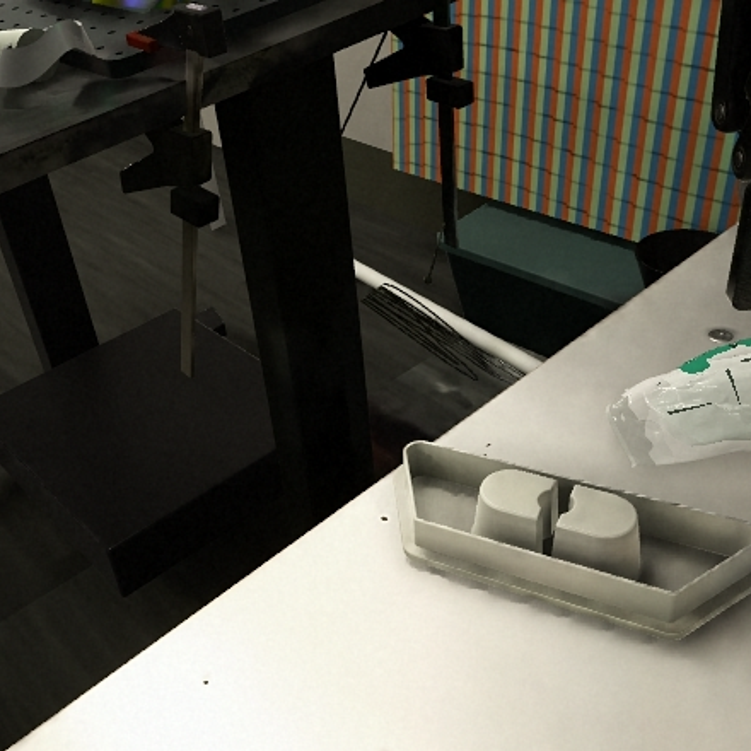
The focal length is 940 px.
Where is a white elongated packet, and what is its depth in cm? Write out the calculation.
Location: (739, 408)
Edges: (718, 346), (732, 452)
Size in the image = √((732 − 718)² + (452 − 346)²) = 107 px
Physical size ≈ 3.0 cm
Distance = focal length × physical size / size in the image = 940 × 3.0 / 107 = 26.4 cm
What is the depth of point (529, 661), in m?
0.208
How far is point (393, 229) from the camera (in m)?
2.183
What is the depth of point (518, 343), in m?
1.752
